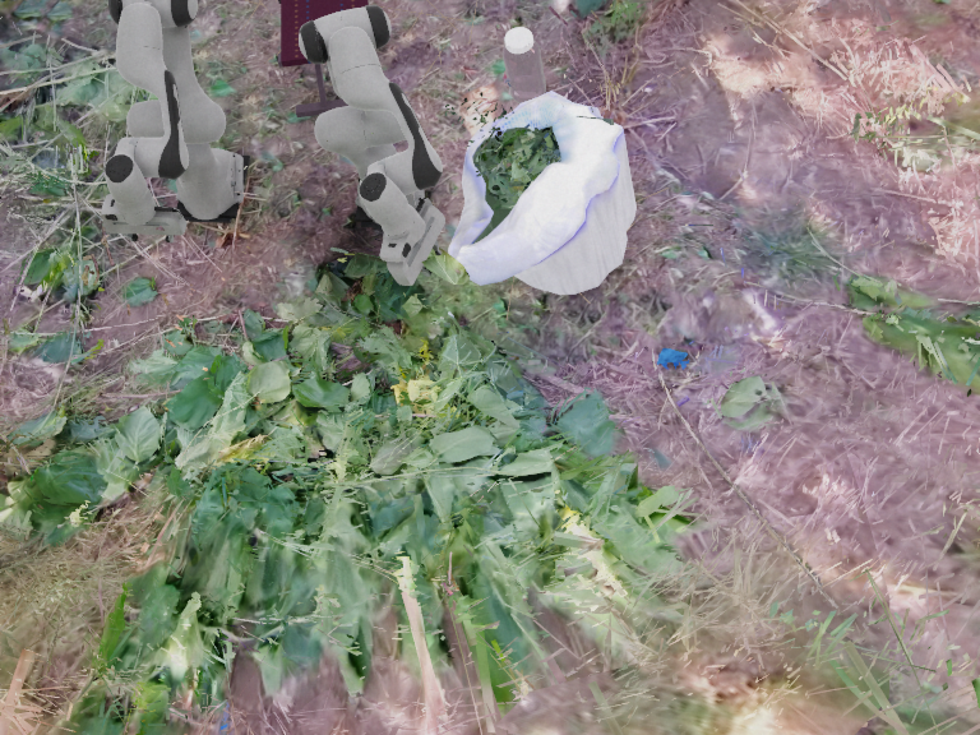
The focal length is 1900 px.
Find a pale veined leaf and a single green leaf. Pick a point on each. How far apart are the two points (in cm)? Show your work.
Pale veined leaf: at (137, 435), depth ≈ 469.1 cm
Single green leaf: at (731, 401), depth ≈ 459.1 cm
Offset in the image plane ≈ 146.0 cm
Depth offset = 469.1 − 459.1 = 10.0 cm
Distance = √(offset in the image plane² + depth offset²) = √(146.0² + 10.0²) = 146.3 cm
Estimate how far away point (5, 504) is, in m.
4.657
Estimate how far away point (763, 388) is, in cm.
457.4
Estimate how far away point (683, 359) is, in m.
4.679
